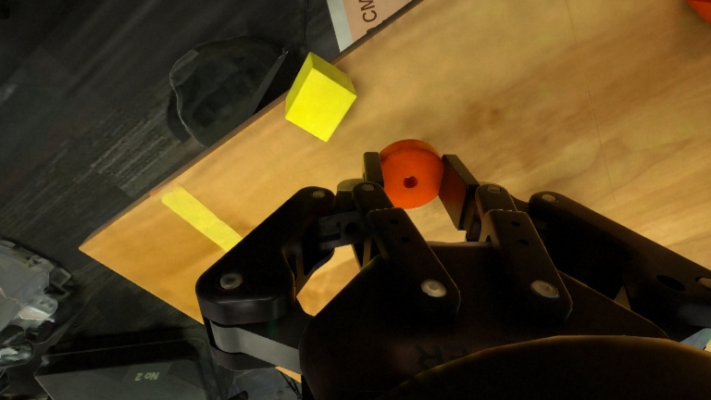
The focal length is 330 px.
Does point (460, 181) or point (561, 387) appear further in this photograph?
point (460, 181)

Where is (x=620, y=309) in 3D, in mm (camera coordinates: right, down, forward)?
(63, 26, 79)

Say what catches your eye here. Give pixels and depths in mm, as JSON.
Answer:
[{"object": "yellow block", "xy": [328, 93], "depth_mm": 187}, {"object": "yellow tape", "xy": [185, 206], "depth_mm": 267}]

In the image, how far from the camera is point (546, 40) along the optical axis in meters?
0.201

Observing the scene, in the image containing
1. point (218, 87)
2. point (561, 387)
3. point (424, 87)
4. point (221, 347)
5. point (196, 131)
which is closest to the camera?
point (561, 387)

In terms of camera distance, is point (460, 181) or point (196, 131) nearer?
point (460, 181)

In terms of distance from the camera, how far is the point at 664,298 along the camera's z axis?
0.271 ft

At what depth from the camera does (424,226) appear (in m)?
0.287

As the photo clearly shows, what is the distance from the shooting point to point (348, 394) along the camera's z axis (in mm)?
59

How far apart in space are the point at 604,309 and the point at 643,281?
0.018 m

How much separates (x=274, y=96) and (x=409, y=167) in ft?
1.661

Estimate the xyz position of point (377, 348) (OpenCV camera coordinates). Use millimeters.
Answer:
(4, 30, 68)

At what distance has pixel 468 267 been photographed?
9.1cm

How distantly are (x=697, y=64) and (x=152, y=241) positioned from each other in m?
0.418

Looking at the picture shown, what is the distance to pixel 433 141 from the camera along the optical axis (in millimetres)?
239

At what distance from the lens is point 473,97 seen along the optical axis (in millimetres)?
221

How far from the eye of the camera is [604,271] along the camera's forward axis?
0.115m

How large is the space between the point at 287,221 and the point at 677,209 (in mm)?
344
